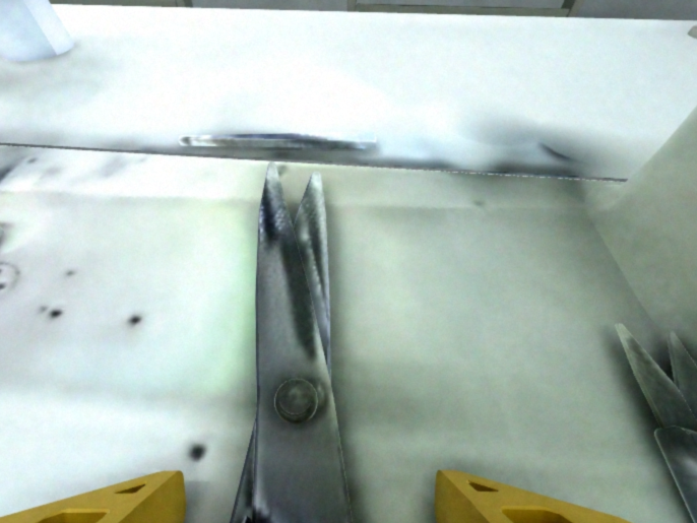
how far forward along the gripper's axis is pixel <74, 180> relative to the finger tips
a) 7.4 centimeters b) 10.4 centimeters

b)

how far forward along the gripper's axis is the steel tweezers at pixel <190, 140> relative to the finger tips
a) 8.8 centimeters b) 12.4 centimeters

b)

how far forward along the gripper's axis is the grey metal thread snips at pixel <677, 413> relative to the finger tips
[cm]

1.3 centimeters

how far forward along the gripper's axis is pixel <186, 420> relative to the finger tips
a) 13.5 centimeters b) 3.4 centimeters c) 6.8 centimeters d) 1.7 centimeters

d)

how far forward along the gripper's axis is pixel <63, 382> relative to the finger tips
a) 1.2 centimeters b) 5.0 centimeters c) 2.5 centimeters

c)

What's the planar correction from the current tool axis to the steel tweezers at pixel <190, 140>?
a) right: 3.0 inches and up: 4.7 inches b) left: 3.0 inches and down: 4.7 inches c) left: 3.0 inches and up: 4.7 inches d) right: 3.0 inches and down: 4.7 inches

c)

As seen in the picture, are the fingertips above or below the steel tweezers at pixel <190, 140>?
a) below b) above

a)

